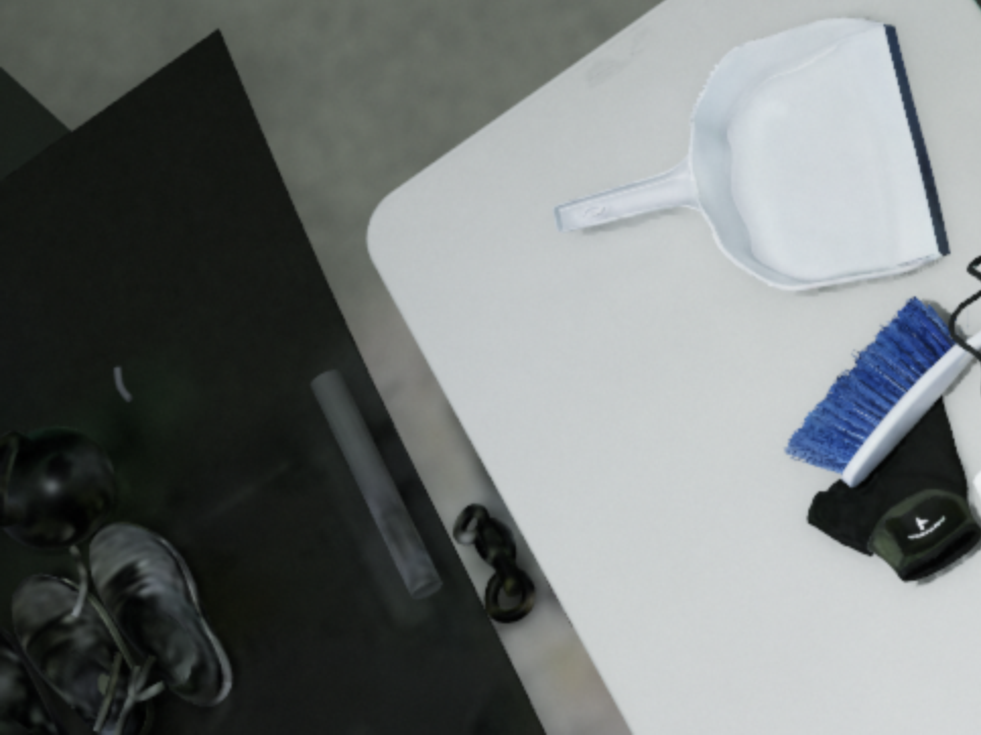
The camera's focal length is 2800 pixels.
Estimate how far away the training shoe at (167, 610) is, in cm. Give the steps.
Real span ≈ 11.2 cm
Edges: (125, 635), (198, 593)
Span in the image = √((198 - 125)² + (635 - 593)²) = 84 px
Distance = focal length × real span / span in the image = 2800 × 11.2 / 84 = 373.3 cm
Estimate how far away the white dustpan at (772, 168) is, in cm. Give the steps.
Real span ≈ 34.2 cm
Edges: (554, 223), (921, 131)
Span in the image = √((921 - 554)² + (223 - 131)²) = 378 px
Distance = focal length × real span / span in the image = 2800 × 34.2 / 378 = 253.3 cm
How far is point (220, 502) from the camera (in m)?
3.618
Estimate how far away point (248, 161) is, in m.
3.778
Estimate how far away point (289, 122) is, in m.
3.788
